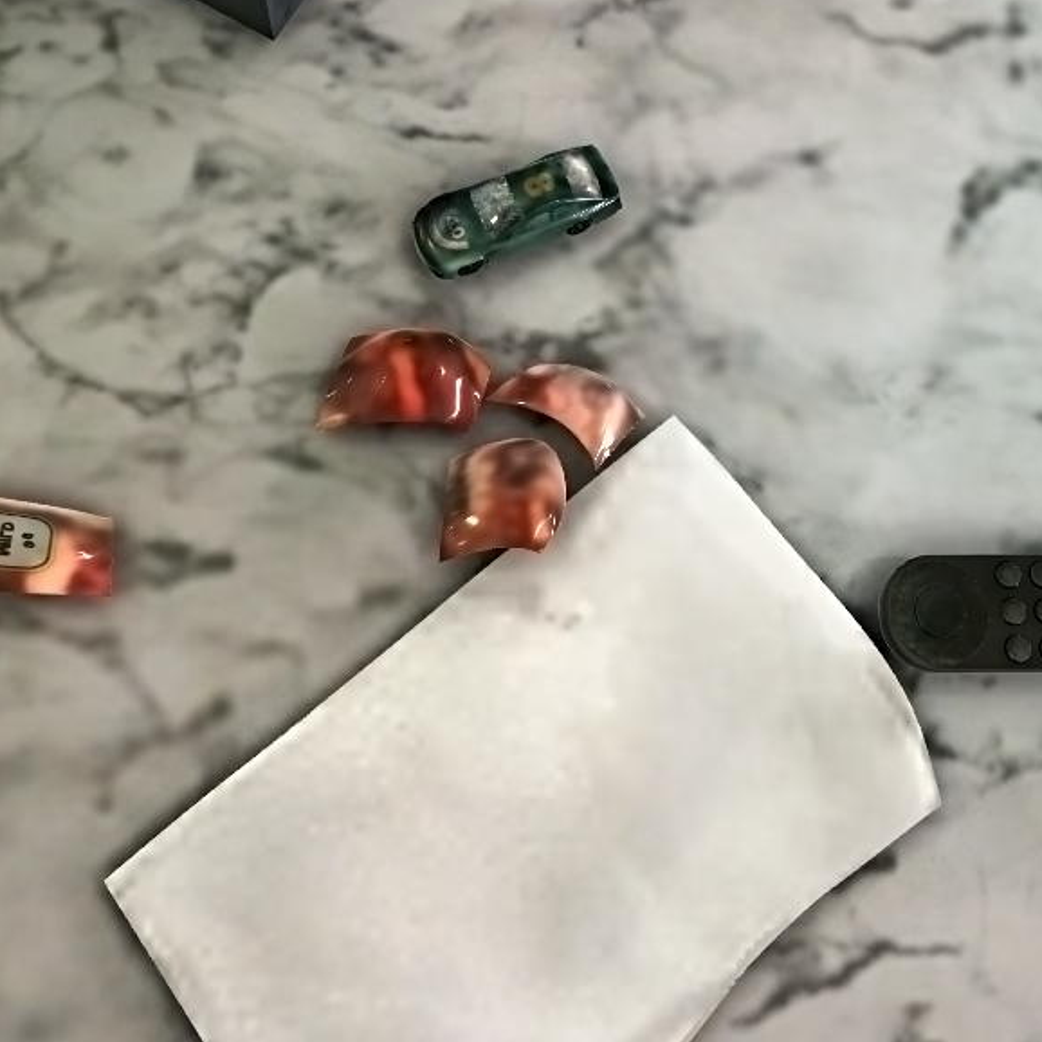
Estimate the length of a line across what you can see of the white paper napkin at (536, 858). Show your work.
Real size: about 14.2 cm
Edge pixels: (374, 659), (682, 1038)
Size in pixels = sqrt((682 - 374)^2 + (1038 - 659)^2) = 488 px
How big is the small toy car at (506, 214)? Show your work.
Real size: about 7.2 cm
Edge pixels: (416, 249), (612, 175)
Size in pixels = sqrt((612 - 416)^2 + (249 - 175)^2) = 210 px
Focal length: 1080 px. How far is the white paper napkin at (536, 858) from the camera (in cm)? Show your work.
Distance = focal length * real size / size in pixels = 1080 * 14.2 / 488 = 31.4 cm
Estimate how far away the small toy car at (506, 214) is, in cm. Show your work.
Distance = focal length * real size / size in pixels = 1080 * 7.2 / 210 = 37.0 cm
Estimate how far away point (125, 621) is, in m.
0.33
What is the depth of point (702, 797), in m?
0.33
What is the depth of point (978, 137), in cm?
41.1
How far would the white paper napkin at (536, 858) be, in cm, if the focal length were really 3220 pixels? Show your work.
Distance = focal length * real size / size in pixels = 3220 * 14.2 / 488 = 93.7 cm
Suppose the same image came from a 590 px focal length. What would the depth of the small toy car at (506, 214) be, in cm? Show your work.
Distance = focal length * real size / size in pixels = 590 * 7.2 / 210 = 20.2 cm
